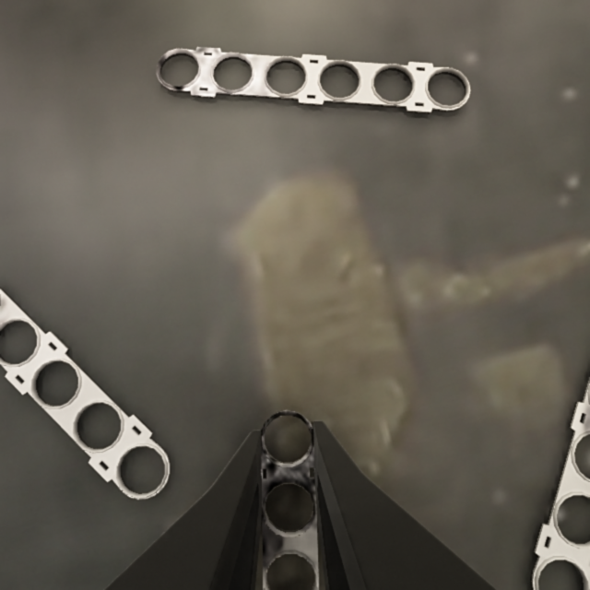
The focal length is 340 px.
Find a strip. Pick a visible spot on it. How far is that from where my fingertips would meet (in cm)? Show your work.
Where the fingertips would meet: pixel (287, 441), depth ≈ 10.8 cm
Strip: pixel (299, 476), depth ≈ 10.3 cm
Forward = object depth - fingertip depth = 10.3 - 10.8 = -0.5 cm
Right of the fingertips ≈ 0.4 cm
Down from the fingertips ≈ 0.8 cm
Total distance = √(forward² + right² + down²) = √((-0.5)² + 0.4² + 0.8²) = 1.0 cm
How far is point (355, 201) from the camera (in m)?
0.122
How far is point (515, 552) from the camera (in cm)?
10.6
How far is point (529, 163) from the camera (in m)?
0.124
